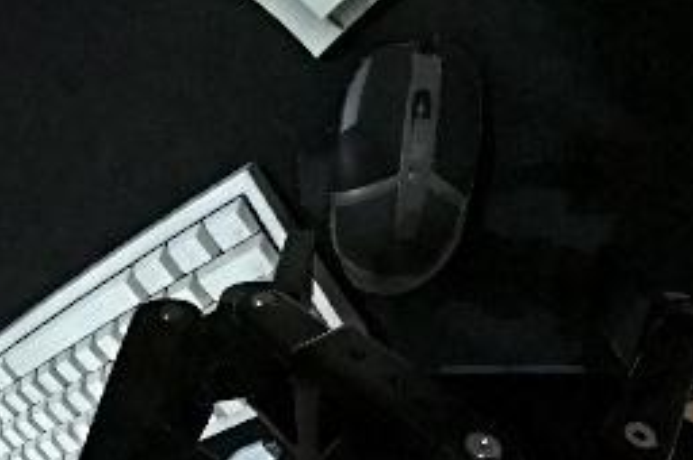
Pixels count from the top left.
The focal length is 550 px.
Operator: Give the lateral move that would center the gripper on the point at column 39, row 106.
Robot: 20 cm left
Operator: Am I, at my fingertips, closer than 4.3 cm to the black mouse at pixel column 388, row 131? (Y/N)
Robot: N
Operator: Determine the axial distance between the fingertips and the point at column 39, row 106.
Robot: About 10 cm
